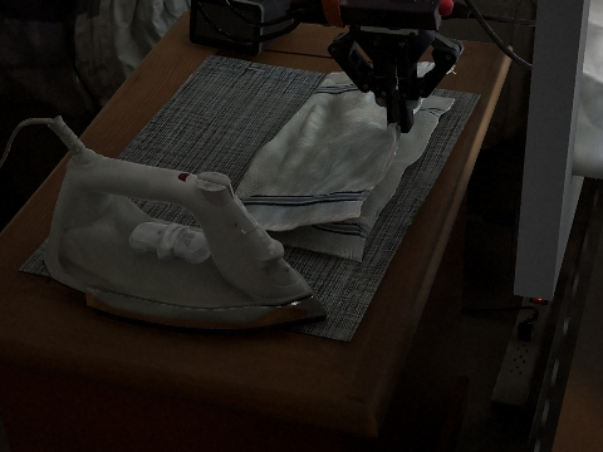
### In this picture, how far from the camera is the white clothes iron at (88,239)?
A. 0.54 metres
B. 1.10 metres
B

### Can you measure the spot at pixel (266,48) to the white clothes iron at (88,239)?
A. 0.49 metres
B. 0.23 metres
A

### is the black plug at (526,332) closer than 3.4 metres to the camera
A. Yes
B. No
A

### Kindly provide the distance between the spot at pixel (588,188) and the black plug at (526,332).
A. 0.85 metres
B. 0.50 metres
B

### distance from camera to the spot at pixel (361,133)?
A. 2.68 metres
B. 1.26 metres
B

### Where along the depth axis is the spot at pixel (588,188), counting from the camera?
A. 1.39 metres
B. 2.34 metres
B

### How far apart are the spot at pixel (263,121) and the spot at pixel (361,133) in real space, point to point?
A. 0.42 metres
B. 0.15 metres
C. 0.25 metres
B

